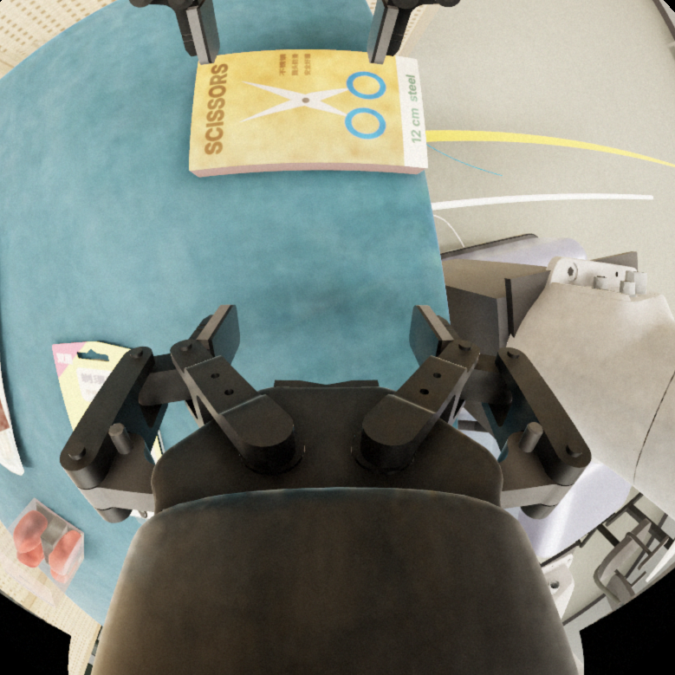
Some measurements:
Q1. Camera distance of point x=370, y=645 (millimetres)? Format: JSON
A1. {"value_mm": 17}

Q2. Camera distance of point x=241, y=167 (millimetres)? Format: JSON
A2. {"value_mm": 170}

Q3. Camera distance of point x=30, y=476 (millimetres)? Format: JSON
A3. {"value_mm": 226}

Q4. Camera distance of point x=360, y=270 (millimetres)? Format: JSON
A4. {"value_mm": 210}

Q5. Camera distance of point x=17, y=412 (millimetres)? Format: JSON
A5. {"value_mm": 205}

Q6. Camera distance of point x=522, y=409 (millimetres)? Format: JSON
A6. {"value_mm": 84}

